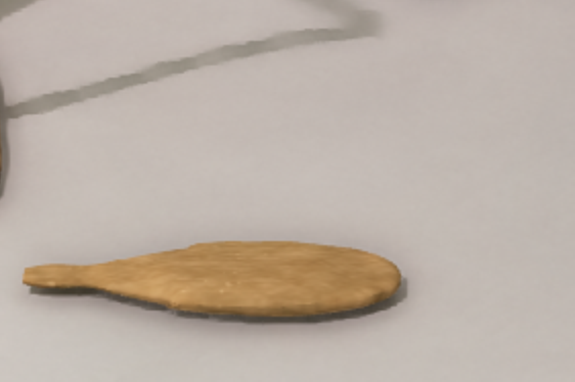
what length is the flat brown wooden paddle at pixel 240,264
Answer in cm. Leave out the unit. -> 10.9
